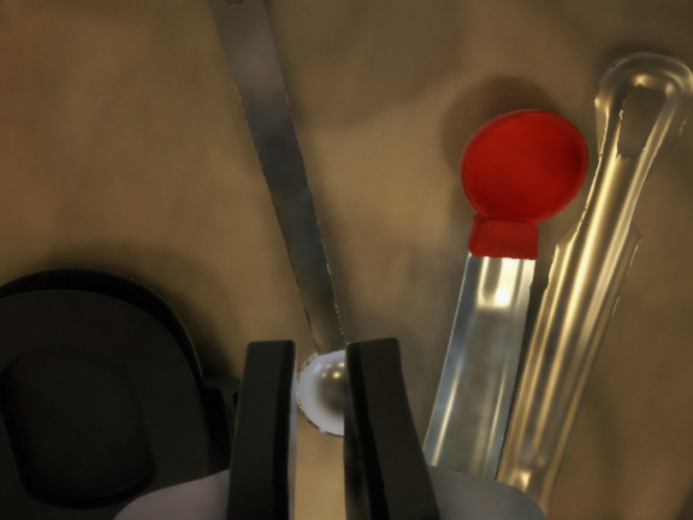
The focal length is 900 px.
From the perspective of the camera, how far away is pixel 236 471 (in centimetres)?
9.4

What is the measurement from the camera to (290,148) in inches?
6.88

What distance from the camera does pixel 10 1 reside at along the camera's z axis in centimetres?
16.7

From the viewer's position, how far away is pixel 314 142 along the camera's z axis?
180 millimetres

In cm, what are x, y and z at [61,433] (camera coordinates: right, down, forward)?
(-6.1, 3.7, 18.9)

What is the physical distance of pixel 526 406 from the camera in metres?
0.201

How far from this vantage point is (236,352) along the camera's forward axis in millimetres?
197

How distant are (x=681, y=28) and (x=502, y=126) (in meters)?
0.038

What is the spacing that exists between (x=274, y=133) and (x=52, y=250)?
5.5 centimetres

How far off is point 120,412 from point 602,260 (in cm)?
10.6

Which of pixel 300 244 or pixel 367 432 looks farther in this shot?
pixel 300 244

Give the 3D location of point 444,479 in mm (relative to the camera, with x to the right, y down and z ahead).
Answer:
(11, 24, 99)

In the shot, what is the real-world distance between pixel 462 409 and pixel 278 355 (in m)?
0.088

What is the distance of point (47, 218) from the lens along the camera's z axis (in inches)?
7.23

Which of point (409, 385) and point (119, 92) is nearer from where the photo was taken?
point (119, 92)

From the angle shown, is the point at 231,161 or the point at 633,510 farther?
the point at 633,510

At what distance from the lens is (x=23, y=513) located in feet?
0.632

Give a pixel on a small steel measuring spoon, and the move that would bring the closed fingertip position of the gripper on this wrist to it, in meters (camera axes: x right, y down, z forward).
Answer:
(270, 117), offset (-0.011, -0.047, 0.047)
